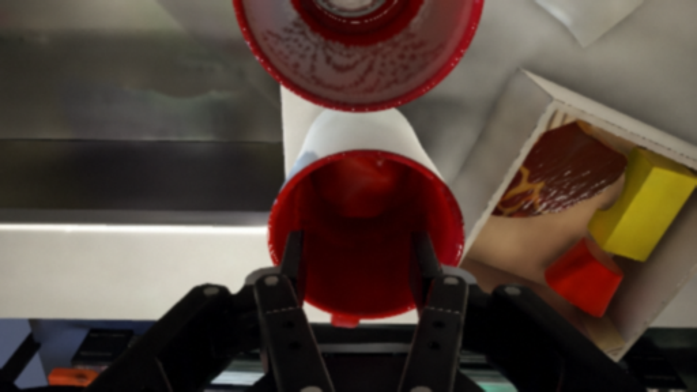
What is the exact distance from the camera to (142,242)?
36.2 centimetres

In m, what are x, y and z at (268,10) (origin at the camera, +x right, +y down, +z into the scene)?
(-0.033, -0.078, 0.218)

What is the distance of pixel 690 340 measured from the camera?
0.451 m

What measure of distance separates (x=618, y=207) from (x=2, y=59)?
522 mm

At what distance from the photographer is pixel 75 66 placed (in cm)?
47.5

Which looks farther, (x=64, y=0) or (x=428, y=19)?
(x=64, y=0)

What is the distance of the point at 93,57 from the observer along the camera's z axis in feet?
1.549

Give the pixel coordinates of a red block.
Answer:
(583,281)

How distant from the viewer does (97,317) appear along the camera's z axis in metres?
0.393

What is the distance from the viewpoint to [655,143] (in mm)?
259

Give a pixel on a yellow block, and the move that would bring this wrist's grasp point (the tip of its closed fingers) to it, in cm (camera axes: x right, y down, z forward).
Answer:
(637, 210), offset (16.8, -1.4, 9.4)

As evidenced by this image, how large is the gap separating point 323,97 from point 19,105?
420mm

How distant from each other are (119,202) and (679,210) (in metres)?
0.379

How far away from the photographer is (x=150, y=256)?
0.367 metres

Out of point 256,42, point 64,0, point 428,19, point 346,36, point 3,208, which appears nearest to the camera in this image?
point 256,42

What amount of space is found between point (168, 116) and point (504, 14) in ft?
1.083

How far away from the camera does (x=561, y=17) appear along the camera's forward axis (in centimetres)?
28.5

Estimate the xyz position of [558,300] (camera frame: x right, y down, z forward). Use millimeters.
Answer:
(145, 72, 358)

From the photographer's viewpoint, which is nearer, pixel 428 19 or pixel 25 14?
pixel 428 19
